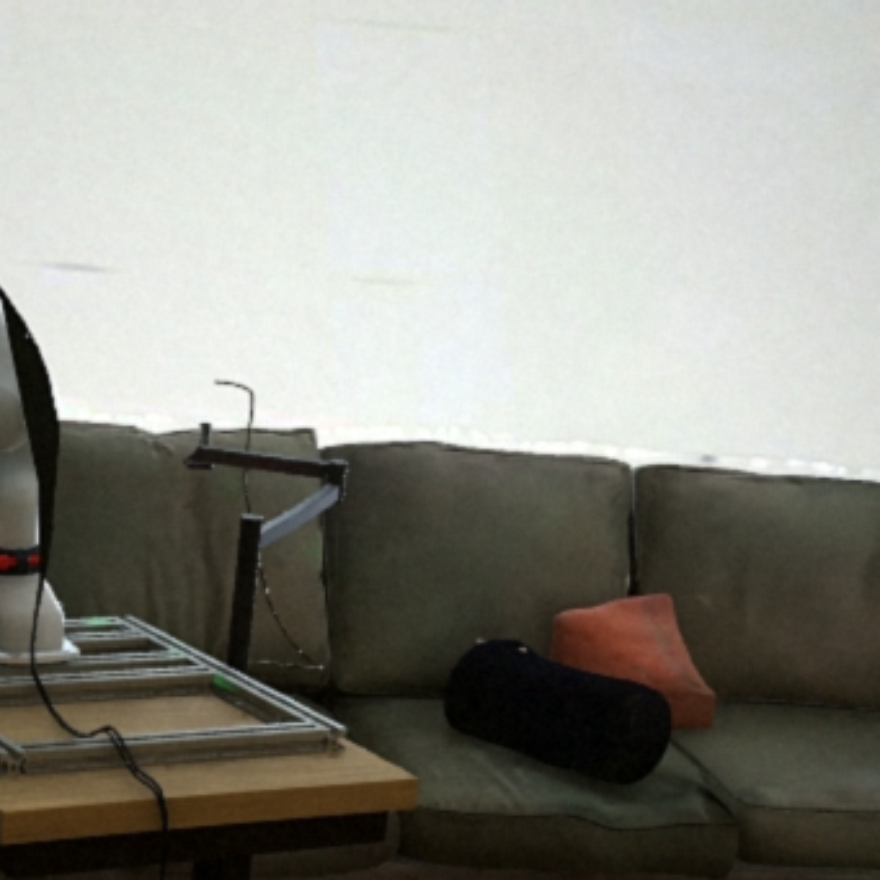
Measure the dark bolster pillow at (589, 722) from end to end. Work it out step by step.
True size ~ 41.1 cm
Opposite edges: (452, 673), (665, 749)
Size in pixels = sqrt((665 - 452)**2 + (749 - 673)**2) = 226 px
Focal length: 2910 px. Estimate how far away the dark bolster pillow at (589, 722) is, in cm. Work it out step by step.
Depth = focal length * true size / size in pixels = 2910 * 41.1 / 226 = 529.2 cm
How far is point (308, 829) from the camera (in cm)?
380.8
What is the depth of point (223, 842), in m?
3.741
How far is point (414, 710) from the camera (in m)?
5.354
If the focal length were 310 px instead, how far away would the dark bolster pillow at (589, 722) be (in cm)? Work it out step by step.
Depth = focal length * true size / size in pixels = 310 * 41.1 / 226 = 56.4 cm
